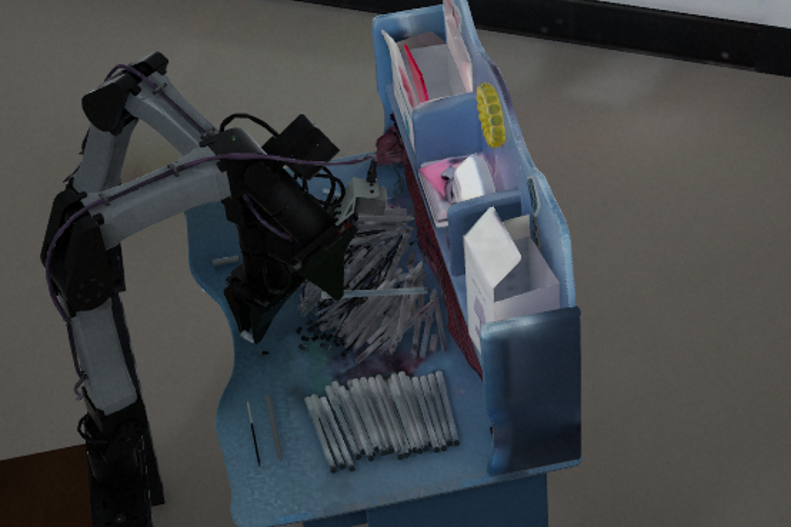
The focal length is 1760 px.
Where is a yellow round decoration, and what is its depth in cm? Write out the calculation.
Position in the image: (490, 129)
Opposite edges: (484, 82), (496, 146)
Size in pixels = √((496 − 484)² + (146 − 82)²) = 65 px
Physical size ≈ 9.3 cm
Distance from the camera = focal length × physical size / size in pixels = 1760 × 9.3 / 65 = 251.8 cm
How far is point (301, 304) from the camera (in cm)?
266.2
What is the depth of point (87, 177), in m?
2.692
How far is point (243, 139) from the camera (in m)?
2.264
